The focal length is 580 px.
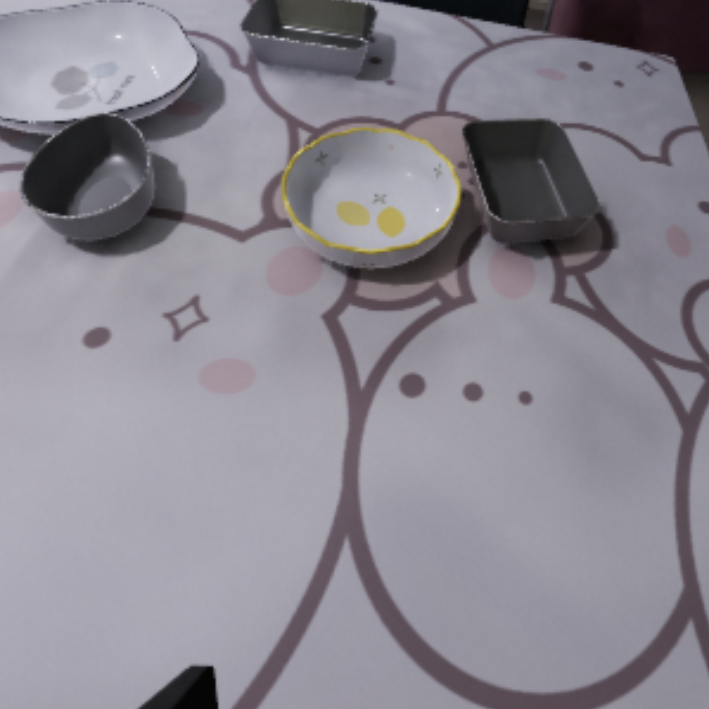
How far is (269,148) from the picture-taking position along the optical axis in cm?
54.9

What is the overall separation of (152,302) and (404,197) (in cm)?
21.1

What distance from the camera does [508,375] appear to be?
0.428 metres

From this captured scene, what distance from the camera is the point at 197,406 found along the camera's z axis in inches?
16.91

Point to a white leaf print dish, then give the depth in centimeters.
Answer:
(5, 60), 59.0 centimeters

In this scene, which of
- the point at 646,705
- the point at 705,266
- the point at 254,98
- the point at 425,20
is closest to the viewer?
the point at 646,705

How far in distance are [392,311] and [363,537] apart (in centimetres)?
15.6

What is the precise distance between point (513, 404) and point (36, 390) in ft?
1.003

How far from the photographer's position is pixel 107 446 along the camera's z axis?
420 mm

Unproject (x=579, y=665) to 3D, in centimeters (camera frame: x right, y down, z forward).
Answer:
(12.8, 16.2, 34.6)

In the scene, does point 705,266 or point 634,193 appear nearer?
point 705,266

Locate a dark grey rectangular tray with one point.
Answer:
(520, 176)

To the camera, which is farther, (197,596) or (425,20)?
(425,20)

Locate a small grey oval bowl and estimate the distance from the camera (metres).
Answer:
(103,190), 0.523 metres

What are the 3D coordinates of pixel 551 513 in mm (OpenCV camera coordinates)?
(128, 95, 382)

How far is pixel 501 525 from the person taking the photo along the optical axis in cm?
38.2

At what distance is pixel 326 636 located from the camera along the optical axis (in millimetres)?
364

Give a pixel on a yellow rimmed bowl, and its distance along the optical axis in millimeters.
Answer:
(347,200), 510 millimeters

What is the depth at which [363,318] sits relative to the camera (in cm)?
45.6

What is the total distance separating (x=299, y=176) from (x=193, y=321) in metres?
0.144

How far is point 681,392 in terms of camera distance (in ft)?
1.357
